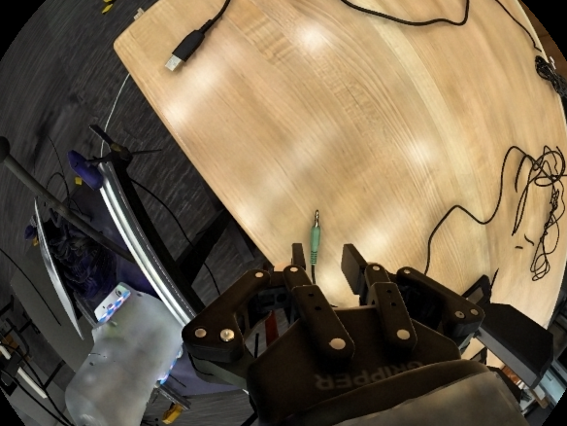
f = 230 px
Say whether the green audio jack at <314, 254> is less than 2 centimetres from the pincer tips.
no
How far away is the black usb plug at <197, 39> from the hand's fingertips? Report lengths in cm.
20.6 centimetres
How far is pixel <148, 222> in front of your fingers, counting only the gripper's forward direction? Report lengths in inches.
6.4 inches
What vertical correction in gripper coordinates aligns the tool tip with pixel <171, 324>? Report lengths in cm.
down: 18.4 centimetres
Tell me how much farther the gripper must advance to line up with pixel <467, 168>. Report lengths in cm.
3.8 centimetres
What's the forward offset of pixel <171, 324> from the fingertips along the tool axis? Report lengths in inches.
3.9 inches
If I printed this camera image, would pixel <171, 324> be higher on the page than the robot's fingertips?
no
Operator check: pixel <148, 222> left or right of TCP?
left
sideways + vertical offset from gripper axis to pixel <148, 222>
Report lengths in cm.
left: 25.0 centimetres / down: 2.7 centimetres
